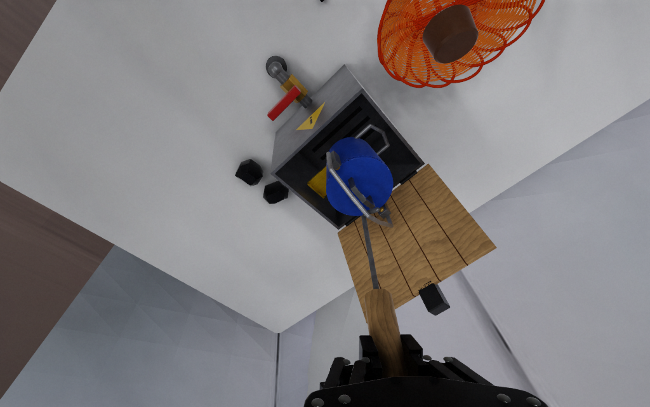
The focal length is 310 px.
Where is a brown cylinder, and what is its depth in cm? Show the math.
Location: (439, 39)
Opposite edges: (438, 12), (465, 54)
Size in pixels = √((465 - 438)² + (54 - 12)²) = 50 px
Actual size ≈ 5.8 cm
Distance = focal length · actual size / size in pixels = 310 · 5.8 / 50 = 36.0 cm
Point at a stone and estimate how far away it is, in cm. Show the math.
Location: (252, 174)
Opposite edges: (239, 165), (260, 179)
Size in pixels = √((260 - 239)² + (179 - 165)²) = 25 px
Actual size ≈ 3.6 cm
Distance = focal length · actual size / size in pixels = 310 · 3.6 / 25 = 44.6 cm
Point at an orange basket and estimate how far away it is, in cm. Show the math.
Location: (409, 26)
Opposite edges: (377, 43), (512, 43)
Size in pixels = 512 - 377 = 135 px
Actual size ≈ 15.2 cm
Distance = focal length · actual size / size in pixels = 310 · 15.2 / 135 = 34.9 cm
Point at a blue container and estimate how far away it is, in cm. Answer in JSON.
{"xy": [341, 152], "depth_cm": 30.8}
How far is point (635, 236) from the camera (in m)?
0.367
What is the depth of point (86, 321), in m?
0.548
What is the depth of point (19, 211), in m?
1.288
